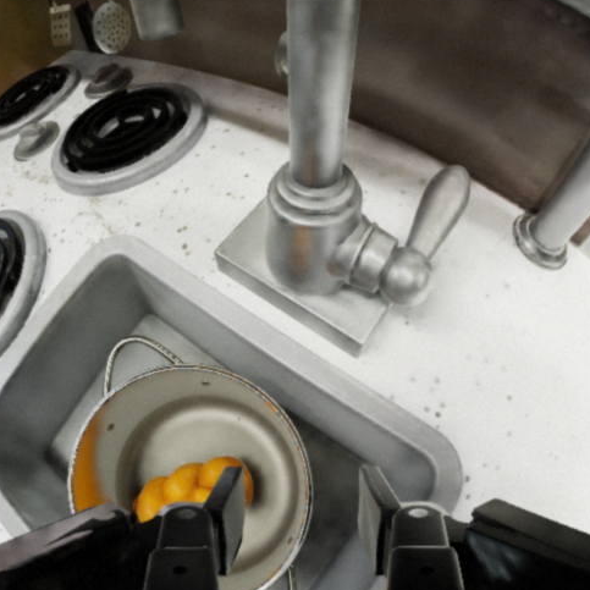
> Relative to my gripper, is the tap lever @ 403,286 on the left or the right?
Right, that's it.
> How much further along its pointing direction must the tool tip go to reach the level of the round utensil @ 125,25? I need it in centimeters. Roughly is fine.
7 cm forward.
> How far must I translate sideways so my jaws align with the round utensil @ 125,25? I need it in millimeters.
Close to 135 mm left.
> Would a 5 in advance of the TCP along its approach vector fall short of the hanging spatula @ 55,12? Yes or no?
no
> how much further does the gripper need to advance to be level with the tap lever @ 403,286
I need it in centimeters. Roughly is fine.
Estimated 2 cm.
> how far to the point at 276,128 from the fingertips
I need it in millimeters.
The fingertips are 243 mm from the point at 276,128.
